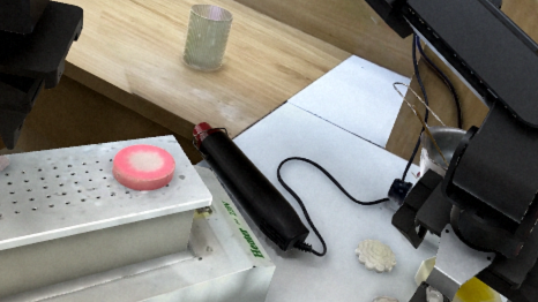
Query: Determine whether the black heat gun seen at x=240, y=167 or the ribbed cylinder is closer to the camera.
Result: The black heat gun.
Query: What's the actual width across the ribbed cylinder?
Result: 6.8 centimeters.
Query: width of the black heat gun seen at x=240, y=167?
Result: 4.2 centimeters.
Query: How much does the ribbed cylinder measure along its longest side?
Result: 11.2 centimeters.
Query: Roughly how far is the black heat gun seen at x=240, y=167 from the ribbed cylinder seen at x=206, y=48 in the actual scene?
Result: 31.6 centimeters.
